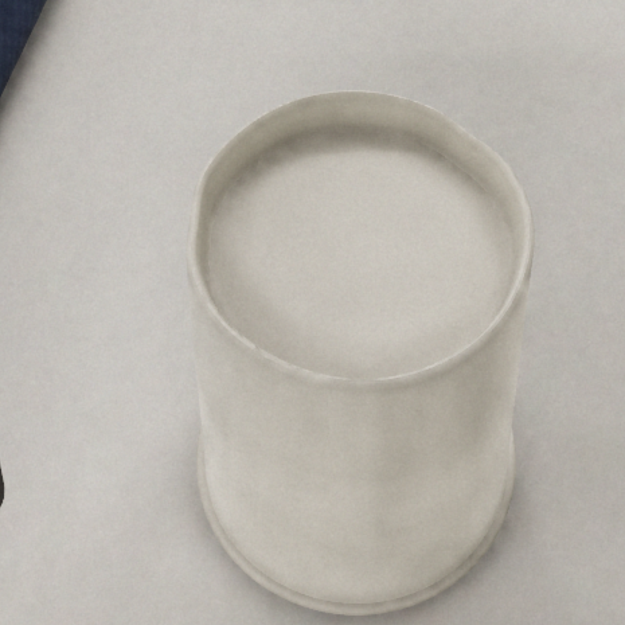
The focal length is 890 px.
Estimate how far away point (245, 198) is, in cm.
14.4
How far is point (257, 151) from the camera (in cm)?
14.6
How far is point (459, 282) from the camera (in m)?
0.137
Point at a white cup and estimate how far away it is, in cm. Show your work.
Location: (325, 465)
Edge pixels: (192, 339), (518, 365)
Size in the image = sqrt((518 - 192)**2 + (365 - 339)**2) = 327 px
True size ~ 5.2 cm
Depth = focal length * true size / size in the image = 890 * 5.2 / 327 = 14.2 cm
